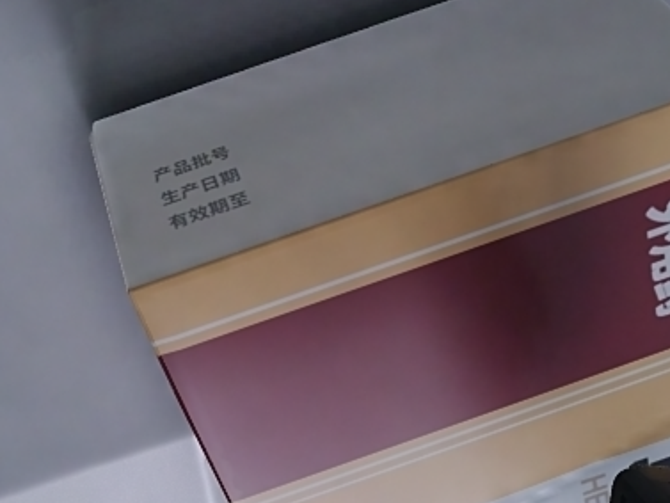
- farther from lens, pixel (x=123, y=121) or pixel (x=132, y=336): Pixel (x=132, y=336)
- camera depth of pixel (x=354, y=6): 14.3 cm
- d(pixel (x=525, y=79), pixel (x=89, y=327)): 6.3 cm
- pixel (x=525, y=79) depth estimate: 12.5 cm
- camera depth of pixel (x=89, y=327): 15.6 cm
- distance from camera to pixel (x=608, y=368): 13.5 cm
